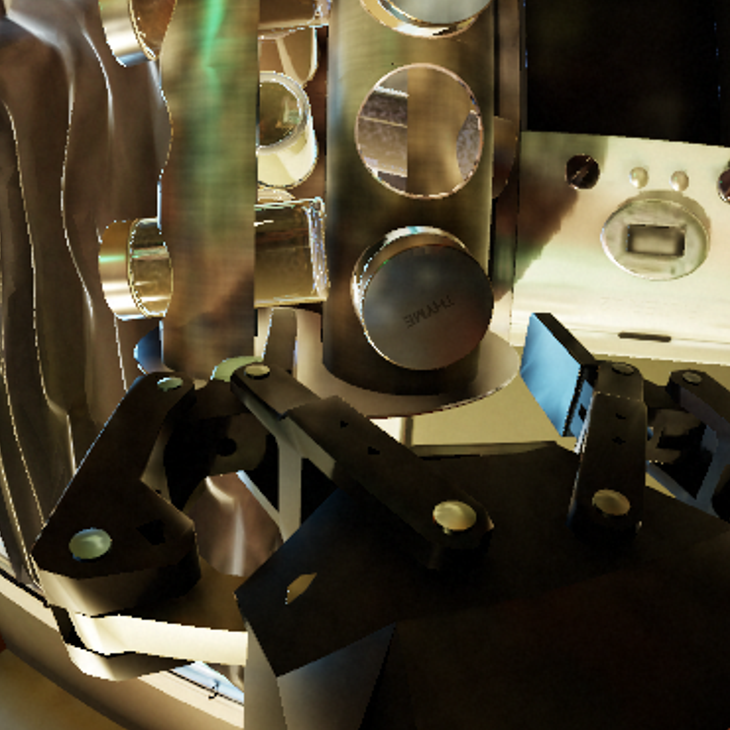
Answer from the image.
Of pixel [77, 217] and pixel [664, 534], the lower depth value goes to pixel [664, 534].
Out of pixel [652, 71] and pixel [199, 394], closest to the camera is pixel [199, 394].
Seen from the camera, pixel [140, 591] lies at a depth of 6.8 cm.
Pixel [593, 485] sits 8.3 cm from the camera.
Taking depth into account, pixel [77, 217] and pixel [199, 394] are 62.0 cm apart.
From where the picture was taken, pixel [363, 79] is about 18.0 cm away.
Pixel [652, 71] lies at a distance from pixel [140, 591] of about 45.7 cm.
